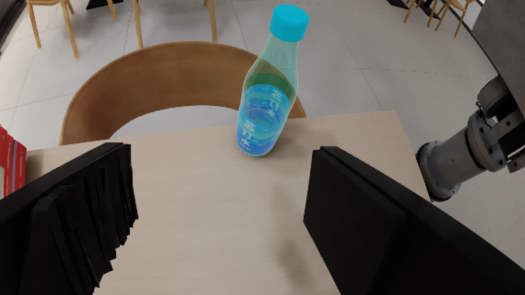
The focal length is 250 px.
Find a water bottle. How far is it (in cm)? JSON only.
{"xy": [269, 86], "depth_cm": 22.4}
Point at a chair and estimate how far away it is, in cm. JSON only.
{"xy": [141, 73], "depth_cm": 49.2}
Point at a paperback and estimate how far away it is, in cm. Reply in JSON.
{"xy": [8, 159], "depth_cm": 26.9}
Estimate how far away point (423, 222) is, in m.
0.030
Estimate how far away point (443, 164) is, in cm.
37.6
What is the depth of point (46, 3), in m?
1.061
